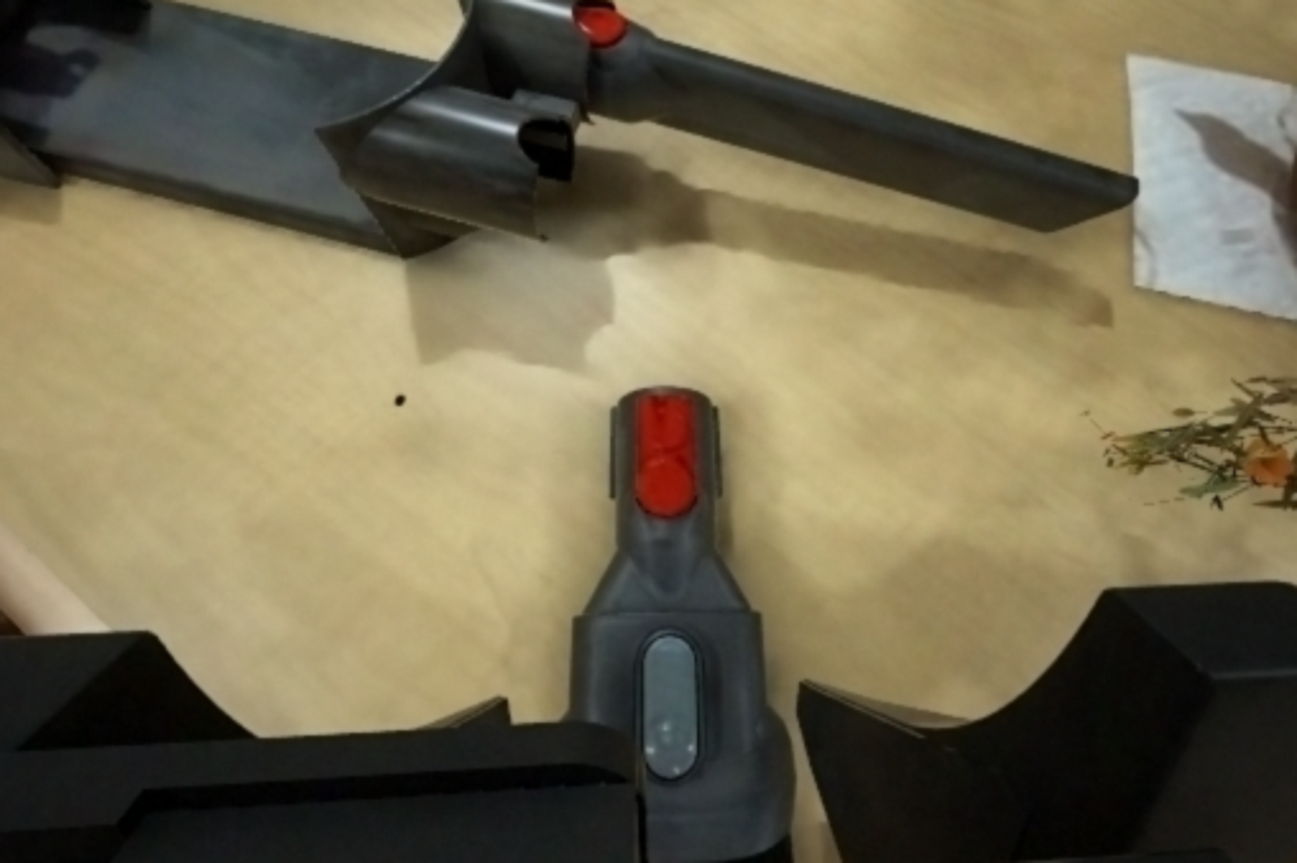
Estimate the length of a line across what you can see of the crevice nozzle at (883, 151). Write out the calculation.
Actual size: about 20.4 cm
Edge pixels: (589, 58), (1092, 218)
Size in the image = sqrt((1092 - 589)^2 + (218 - 58)^2) = 528 px
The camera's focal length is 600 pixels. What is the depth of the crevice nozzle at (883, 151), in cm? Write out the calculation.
Depth = focal length * actual size / size in the image = 600 * 20.4 / 528 = 23.2 cm
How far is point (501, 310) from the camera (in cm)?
24.9
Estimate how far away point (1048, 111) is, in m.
0.299
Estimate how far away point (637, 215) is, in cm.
26.7
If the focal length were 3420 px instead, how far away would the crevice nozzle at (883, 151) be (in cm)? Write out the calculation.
Depth = focal length * actual size / size in the image = 3420 * 20.4 / 528 = 132.1 cm
